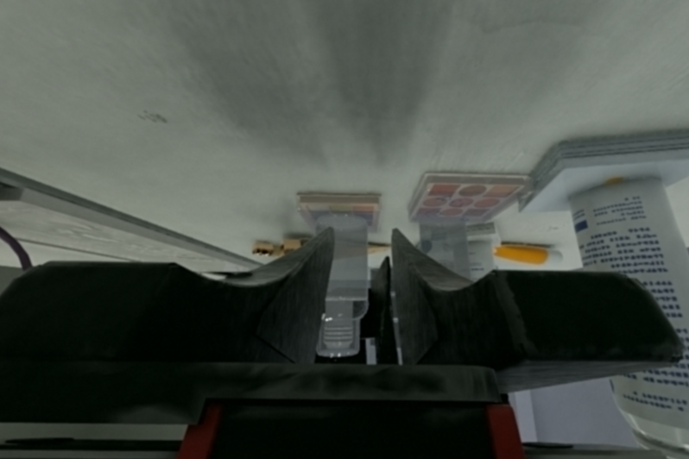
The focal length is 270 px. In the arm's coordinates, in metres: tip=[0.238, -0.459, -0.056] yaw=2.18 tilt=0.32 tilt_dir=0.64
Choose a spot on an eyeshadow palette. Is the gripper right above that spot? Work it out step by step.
Eyeshadow palette: at (463, 191)
Where the gripper would land: (362, 153)
Offset right in the image ≈ 0.064 m
Offset up in the image ≈ -0.022 m
Image right, in the arm's axes = (cos(yaw), sin(yaw)) = (cos(2.18), sin(2.18)) = (-0.572, 0.820)
Image up, in the arm's axes = (-sin(yaw), cos(yaw)) = (-0.820, -0.572)
Move = offset right × image right + offset up × image up = 0.064 × (-0.572, 0.820) + (-0.022) × (-0.820, -0.572) = (-0.019, 0.065) m
Goal = tip + move = (0.238, -0.459) + (-0.019, 0.065) = (0.219, -0.394) m
Distance to move = √((-0.019)² + 0.065²) = 0.068 m
Lined up (within 0.02 m)? 0.068 ≥ 0.02, so no
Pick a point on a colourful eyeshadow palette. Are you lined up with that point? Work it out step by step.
Colourful eyeshadow palette: at (331, 201)
Where the gripper would land: (362, 153)
Offset right in the image ≈ -0.026 m
Offset up in the image ≈ -0.056 m
Image right, in the arm's axes = (cos(yaw), sin(yaw)) = (cos(2.18), sin(2.18)) = (-0.572, 0.820)
Image up, in the arm's axes = (-sin(yaw), cos(yaw)) = (-0.820, -0.572)
Move = offset right × image right + offset up × image up = -0.026 × (-0.572, 0.820) + (-0.056) × (-0.820, -0.572) = (0.061, 0.011) m
Goal = tip + move = (0.238, -0.459) + (0.061, 0.011) = (0.299, -0.448) m
Distance to move = √(0.061² + 0.011²) = 0.062 m
Lined up (within 0.02 m)? 0.062 ≥ 0.02, so no
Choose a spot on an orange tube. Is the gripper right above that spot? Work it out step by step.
Orange tube: at (533, 255)
Where the gripper would land: (362, 153)
Offset right in the image ≈ 0.229 m
Offset up in the image ≈ -0.226 m
Image right, in the arm's axes = (cos(yaw), sin(yaw)) = (cos(2.18), sin(2.18)) = (-0.572, 0.820)
Image up, in the arm's axes = (-sin(yaw), cos(yaw)) = (-0.820, -0.572)
Move = offset right × image right + offset up × image up = 0.229 × (-0.572, 0.820) + (-0.226) × (-0.820, -0.572) = (0.054, 0.317) m
Goal = tip + move = (0.238, -0.459) + (0.054, 0.317) = (0.292, -0.142) m
Distance to move = √(0.054² + 0.317²) = 0.322 m
Lined up (within 0.02 m)? 0.322 ≥ 0.02, so no
